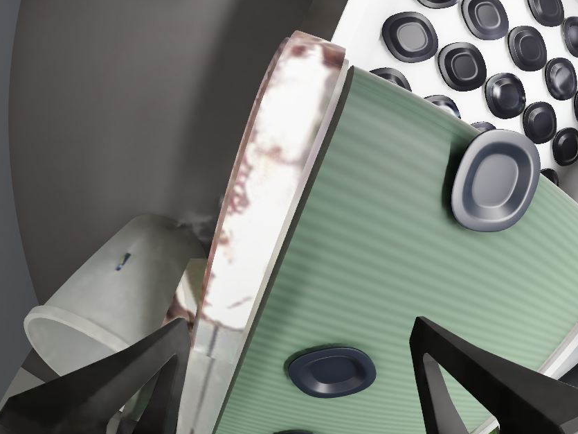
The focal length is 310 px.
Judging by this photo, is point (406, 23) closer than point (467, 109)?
Yes

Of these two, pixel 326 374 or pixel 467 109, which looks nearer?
pixel 326 374

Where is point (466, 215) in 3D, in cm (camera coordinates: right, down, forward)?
(10.0, -0.1, 15.3)

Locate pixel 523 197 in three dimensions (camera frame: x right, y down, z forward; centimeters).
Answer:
(14.1, -1.3, 14.7)

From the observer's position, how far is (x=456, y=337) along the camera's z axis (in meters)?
0.081

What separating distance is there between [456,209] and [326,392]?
169 mm

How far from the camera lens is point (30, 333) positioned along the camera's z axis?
0.803m

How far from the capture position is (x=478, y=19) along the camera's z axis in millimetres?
256

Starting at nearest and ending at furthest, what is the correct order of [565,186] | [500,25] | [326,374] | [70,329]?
[326,374]
[500,25]
[565,186]
[70,329]

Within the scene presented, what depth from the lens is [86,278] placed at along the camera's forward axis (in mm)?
887

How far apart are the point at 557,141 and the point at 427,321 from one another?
1.404ft

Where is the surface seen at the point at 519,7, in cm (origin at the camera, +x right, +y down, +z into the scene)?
(28.5, -27.2, 24.4)

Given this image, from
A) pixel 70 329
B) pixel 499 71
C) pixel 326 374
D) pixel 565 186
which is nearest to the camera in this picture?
pixel 326 374

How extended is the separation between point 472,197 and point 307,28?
0.886ft

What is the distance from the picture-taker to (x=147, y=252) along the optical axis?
1.101 metres

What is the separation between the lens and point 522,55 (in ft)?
0.872

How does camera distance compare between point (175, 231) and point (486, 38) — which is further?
point (175, 231)

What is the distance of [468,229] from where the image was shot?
0.512 ft

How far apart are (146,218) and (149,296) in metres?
0.478

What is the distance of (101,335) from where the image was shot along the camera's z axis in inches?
27.88

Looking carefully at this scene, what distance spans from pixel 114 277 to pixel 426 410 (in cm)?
106.8

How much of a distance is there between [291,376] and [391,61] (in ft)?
1.114

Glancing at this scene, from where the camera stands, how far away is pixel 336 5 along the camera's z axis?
29.0cm
